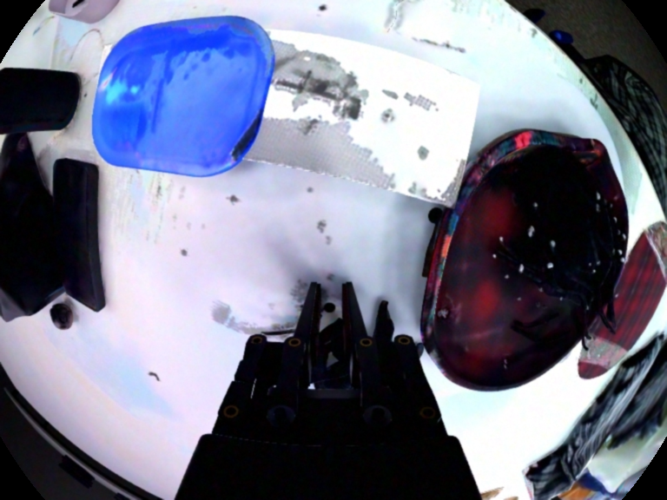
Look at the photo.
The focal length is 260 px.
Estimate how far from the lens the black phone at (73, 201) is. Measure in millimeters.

I'd estimate 164 millimeters.

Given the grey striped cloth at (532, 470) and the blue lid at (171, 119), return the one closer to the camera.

The blue lid sits closer.

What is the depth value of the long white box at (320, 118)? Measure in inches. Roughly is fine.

Looks like 5 inches.

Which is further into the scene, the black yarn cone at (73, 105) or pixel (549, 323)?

The more distant is pixel (549, 323).

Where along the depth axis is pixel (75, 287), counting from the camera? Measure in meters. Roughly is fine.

Its depth is about 0.20 meters.

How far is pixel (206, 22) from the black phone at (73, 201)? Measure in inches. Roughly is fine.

Somewhere around 8 inches.

